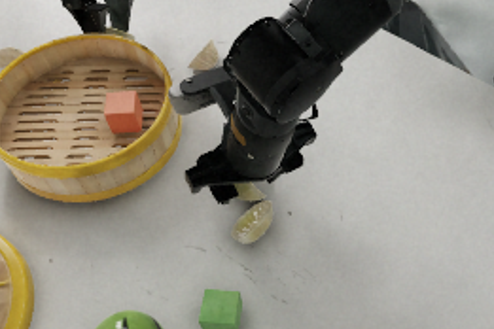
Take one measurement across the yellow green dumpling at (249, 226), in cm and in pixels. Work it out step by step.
Actual size: about 5.6 cm
Edges: (236, 239), (272, 204)
Size in the image = sqrt((272 - 236)^2 + (239 - 204)^2) = 50 px
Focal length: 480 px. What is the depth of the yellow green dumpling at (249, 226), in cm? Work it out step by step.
Distance from the camera = focal length * actual size / size in the image = 480 * 5.6 / 50 = 53.8 cm
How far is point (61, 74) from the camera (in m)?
0.637
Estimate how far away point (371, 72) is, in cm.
68.7
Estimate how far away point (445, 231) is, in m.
0.555
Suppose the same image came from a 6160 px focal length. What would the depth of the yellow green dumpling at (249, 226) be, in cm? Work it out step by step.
Distance from the camera = focal length * actual size / size in the image = 6160 * 5.6 / 50 = 689.9 cm
